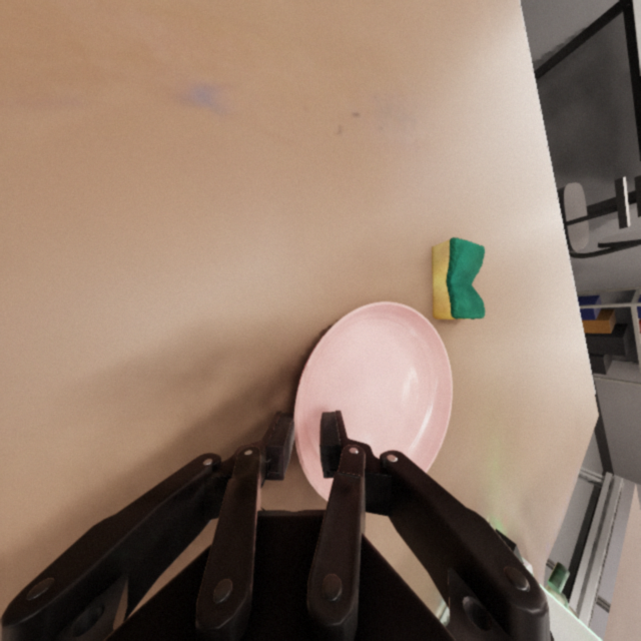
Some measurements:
[request] I wonder which is closer to the gripper fingertips, the point at 446,216 or the point at 412,386. Reply in plain English.
[reply] The point at 412,386 — that one's closer.
[request] What move in the plane perpendicular to the gripper's axis makes the tool tip face the point at 500,321 head-on? No need to be exact. Reply in plain English.
[reply] Translate 33 cm right and 9 cm up.
[request] Project the fingertip-to-point at 500,321 vector onto the approach axis: how long is it? No need to be exact. Reply in plain English.
[reply] 17 cm ahead.
